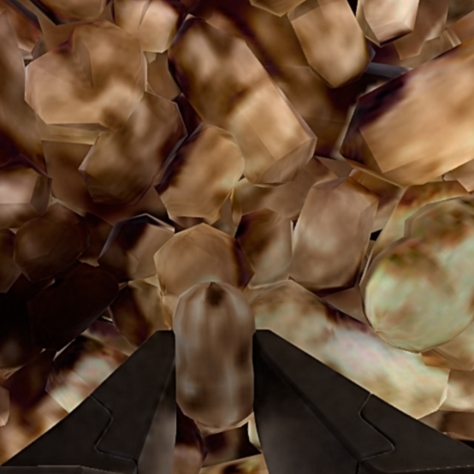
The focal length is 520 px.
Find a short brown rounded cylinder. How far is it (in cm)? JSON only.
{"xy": [220, 351], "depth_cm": 10.1}
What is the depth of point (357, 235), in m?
0.13
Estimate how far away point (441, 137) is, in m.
0.12
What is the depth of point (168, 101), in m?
0.13
